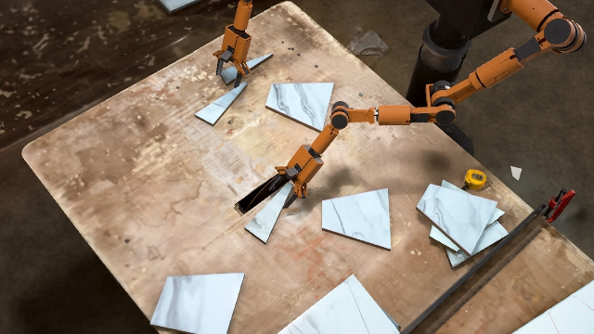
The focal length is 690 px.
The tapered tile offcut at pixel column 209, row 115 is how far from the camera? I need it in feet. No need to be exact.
8
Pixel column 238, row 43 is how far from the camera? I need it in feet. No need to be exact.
7
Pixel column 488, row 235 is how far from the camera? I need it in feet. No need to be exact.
7
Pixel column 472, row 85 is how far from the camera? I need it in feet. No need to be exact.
6
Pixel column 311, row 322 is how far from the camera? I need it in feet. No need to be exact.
6
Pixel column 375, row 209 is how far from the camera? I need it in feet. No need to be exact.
7
